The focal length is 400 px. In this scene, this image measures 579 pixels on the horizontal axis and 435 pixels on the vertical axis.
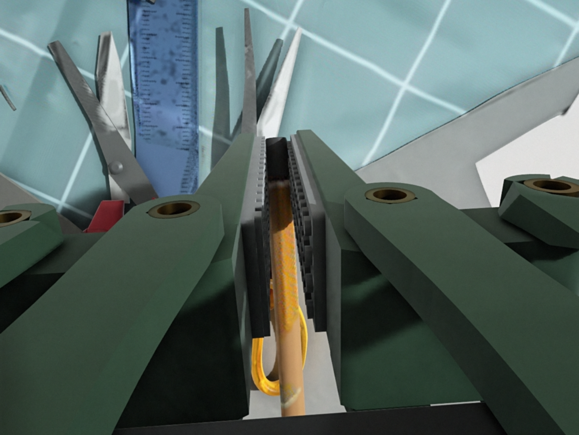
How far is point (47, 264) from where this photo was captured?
0.150 ft

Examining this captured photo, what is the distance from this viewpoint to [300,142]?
4.17 inches

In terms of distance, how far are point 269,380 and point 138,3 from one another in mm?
192

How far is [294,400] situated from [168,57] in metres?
0.154

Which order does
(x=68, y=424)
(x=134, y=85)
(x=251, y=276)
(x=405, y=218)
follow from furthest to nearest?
(x=134, y=85) > (x=251, y=276) > (x=405, y=218) > (x=68, y=424)

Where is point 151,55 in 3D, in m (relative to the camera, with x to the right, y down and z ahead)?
(-0.063, -0.074, 0.184)

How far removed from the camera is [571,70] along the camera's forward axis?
192 millimetres

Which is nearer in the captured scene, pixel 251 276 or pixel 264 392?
pixel 251 276

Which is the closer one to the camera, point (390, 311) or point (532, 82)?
point (390, 311)

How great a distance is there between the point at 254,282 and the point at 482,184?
169 mm

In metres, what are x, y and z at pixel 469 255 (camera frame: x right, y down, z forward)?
(0.015, 0.003, 0.034)

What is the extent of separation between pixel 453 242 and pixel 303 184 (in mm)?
41

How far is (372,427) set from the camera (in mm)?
24

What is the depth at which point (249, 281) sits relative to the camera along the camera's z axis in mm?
62

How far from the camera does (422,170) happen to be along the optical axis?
0.196m

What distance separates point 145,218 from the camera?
0.045m

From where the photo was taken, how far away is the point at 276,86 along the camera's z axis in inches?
7.02
